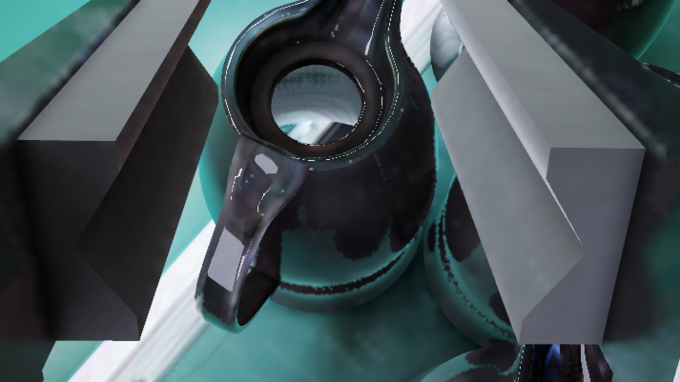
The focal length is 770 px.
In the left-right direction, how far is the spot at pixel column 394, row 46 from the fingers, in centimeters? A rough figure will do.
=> right by 3 cm
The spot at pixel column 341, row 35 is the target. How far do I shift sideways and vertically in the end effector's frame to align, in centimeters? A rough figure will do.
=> right by 1 cm and down by 6 cm
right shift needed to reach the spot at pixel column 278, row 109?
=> nope
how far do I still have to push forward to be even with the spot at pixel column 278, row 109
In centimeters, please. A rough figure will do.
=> approximately 32 cm
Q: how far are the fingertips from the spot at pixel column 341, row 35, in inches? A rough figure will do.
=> approximately 9 in
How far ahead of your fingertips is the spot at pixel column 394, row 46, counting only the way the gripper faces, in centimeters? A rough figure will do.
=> approximately 19 cm
